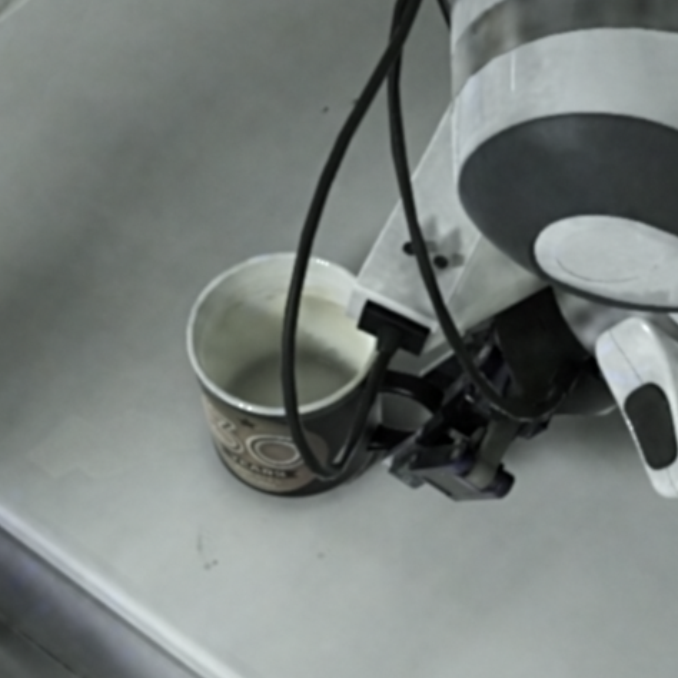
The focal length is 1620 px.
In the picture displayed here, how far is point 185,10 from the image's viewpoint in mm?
1000

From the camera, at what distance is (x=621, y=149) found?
46.4cm

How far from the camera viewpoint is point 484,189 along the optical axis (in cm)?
49.1

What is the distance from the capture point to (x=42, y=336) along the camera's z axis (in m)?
0.872

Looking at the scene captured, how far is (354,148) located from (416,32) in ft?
0.320

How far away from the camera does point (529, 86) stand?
0.473 m

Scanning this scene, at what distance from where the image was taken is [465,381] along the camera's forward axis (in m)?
0.693

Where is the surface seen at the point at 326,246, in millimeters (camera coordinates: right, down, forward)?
(-6, -51, 898)

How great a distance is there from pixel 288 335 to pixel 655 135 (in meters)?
0.123

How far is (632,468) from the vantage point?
0.814 m

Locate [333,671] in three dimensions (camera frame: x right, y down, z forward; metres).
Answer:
(-0.002, 0.157, 0.761)

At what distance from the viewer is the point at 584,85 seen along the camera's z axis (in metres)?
0.466

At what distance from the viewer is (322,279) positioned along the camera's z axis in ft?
2.592

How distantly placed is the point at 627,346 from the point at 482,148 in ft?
0.437

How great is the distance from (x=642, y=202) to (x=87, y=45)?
585 mm

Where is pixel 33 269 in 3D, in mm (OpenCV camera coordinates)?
(-165, -37, 897)
